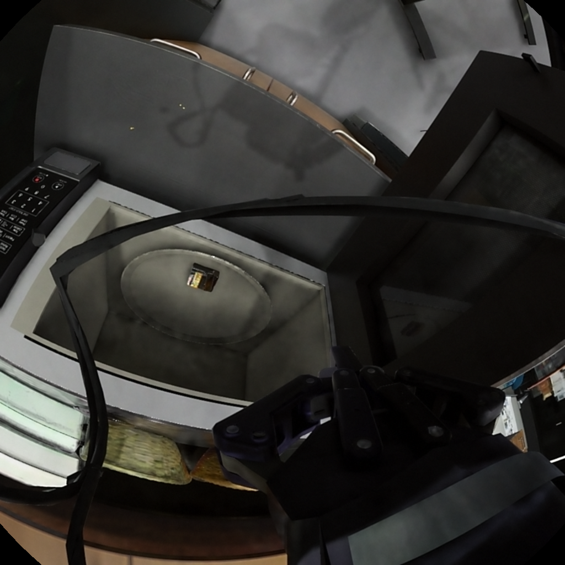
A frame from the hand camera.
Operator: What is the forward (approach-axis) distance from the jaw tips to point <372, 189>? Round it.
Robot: approximately 22 cm
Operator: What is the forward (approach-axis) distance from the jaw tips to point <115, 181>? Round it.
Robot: approximately 19 cm
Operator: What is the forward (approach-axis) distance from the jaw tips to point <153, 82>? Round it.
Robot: approximately 10 cm
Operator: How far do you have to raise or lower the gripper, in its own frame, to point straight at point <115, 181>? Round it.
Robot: up: 19 cm
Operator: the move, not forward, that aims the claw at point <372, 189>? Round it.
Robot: right: 10 cm, up: 17 cm
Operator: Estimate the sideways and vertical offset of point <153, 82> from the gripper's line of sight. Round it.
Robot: left: 20 cm, up: 30 cm
